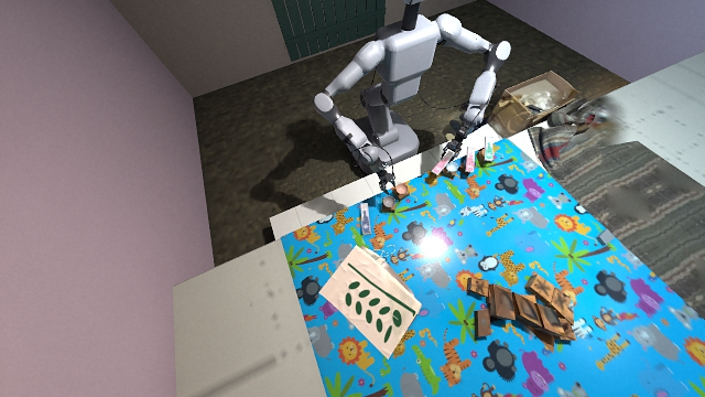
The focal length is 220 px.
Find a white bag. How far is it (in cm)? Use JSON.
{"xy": [396, 303], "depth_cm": 109.3}
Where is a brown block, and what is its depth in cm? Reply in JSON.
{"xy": [522, 314], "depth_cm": 102.8}
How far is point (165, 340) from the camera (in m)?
1.14
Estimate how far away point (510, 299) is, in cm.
106.6
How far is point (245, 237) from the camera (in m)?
1.90
